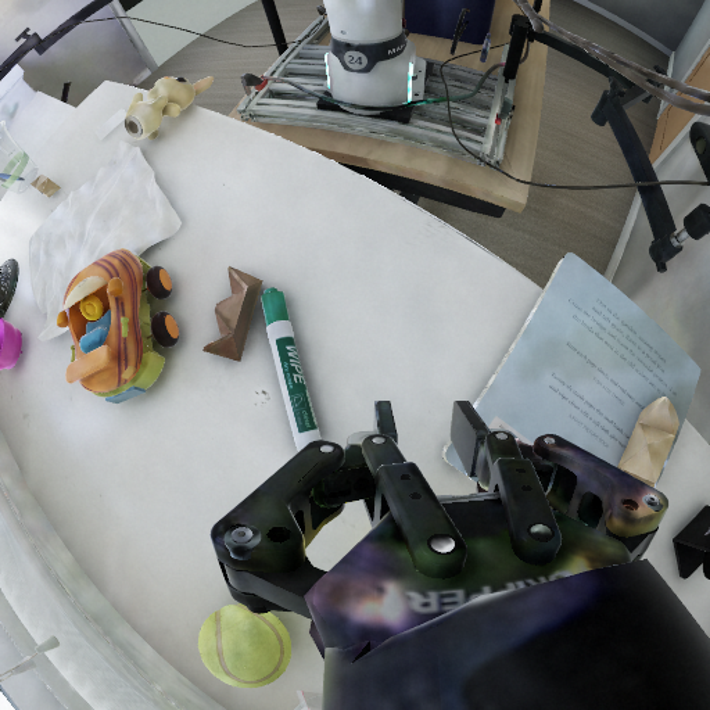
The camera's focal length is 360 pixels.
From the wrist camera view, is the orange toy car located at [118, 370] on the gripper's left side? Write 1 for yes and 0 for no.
1
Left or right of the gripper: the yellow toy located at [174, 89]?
left
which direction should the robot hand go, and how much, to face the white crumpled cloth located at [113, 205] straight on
left: 286 millimeters and up: 148 millimeters
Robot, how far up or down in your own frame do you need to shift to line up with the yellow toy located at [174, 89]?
up: 287 millimeters
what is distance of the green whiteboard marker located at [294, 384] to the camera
roughly 225 millimeters
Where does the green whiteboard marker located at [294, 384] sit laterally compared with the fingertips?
left: 71 millimeters
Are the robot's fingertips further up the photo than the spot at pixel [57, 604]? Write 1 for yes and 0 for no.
1
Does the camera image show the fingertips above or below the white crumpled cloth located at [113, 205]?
below
